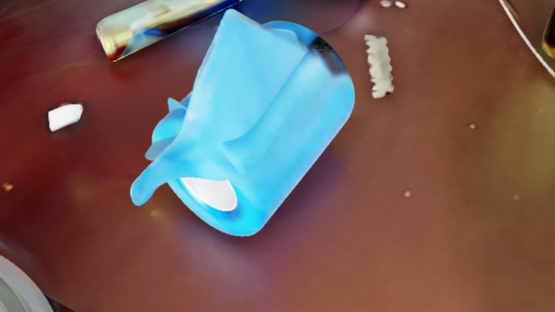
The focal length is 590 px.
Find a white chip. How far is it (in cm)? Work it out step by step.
Pixel: (68, 112)
Endpoints: (49, 122), (82, 108)
Apparent size = sqrt((82 - 49)^2 + (122 - 108)^2) = 36 px
Real size ≈ 1.5 cm
Depth = focal length * real size / apparent size = 590 * 1.5 / 36 = 24.6 cm
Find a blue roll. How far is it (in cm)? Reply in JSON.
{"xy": [249, 82], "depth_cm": 18.3}
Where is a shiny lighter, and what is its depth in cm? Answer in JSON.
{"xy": [143, 27], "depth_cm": 28.2}
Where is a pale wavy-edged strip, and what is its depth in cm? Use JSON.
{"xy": [382, 65], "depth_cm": 26.0}
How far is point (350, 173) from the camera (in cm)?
22.4
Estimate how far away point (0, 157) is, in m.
0.25
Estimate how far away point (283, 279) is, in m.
0.20
